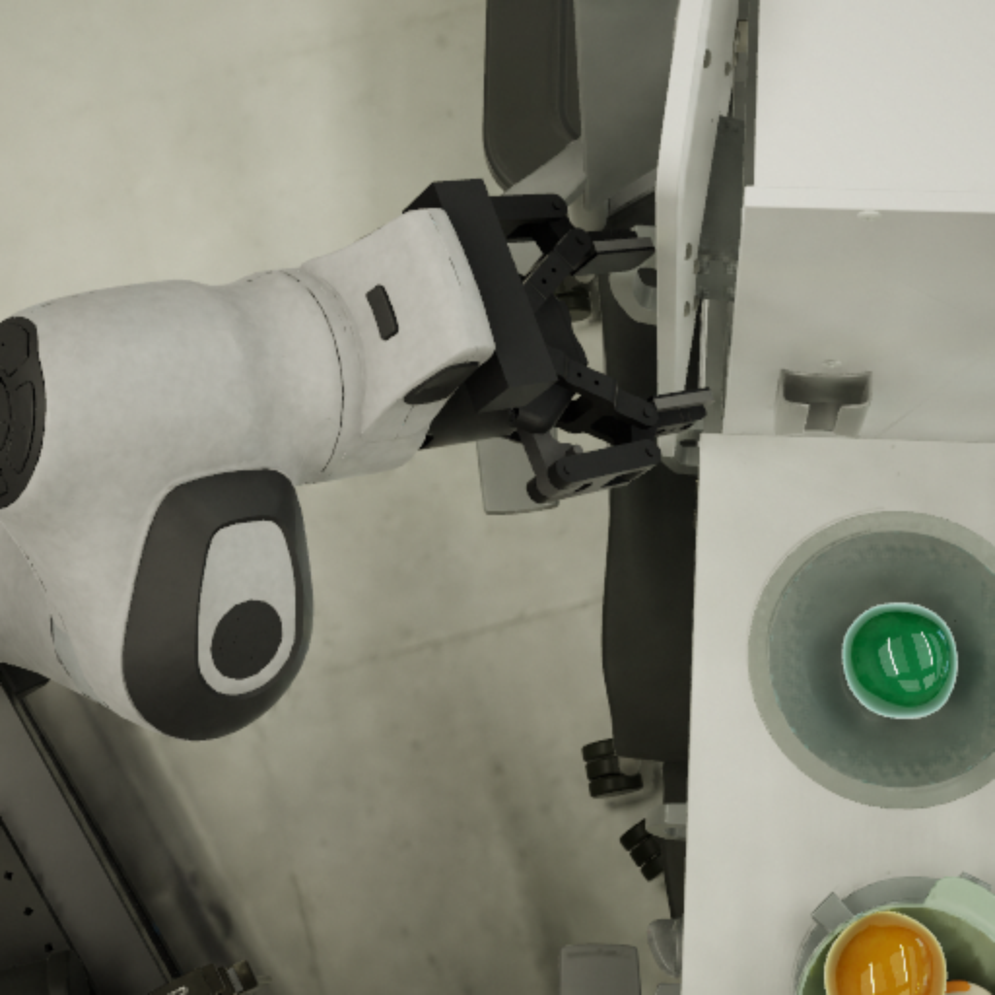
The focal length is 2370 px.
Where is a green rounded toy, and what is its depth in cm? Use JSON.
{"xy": [881, 648], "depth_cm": 131.1}
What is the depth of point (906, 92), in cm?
97.4
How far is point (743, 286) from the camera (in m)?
1.071
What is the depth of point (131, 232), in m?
2.324
